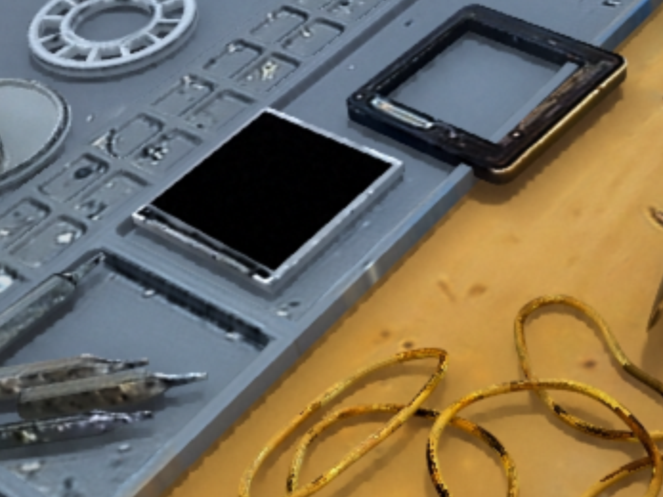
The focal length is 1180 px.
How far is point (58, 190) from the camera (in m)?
0.22
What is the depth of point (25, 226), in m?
0.21
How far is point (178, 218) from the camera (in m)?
0.20
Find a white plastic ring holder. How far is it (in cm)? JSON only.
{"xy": [46, 60], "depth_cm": 24.4}
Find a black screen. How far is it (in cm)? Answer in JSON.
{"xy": [306, 182], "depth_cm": 20.7}
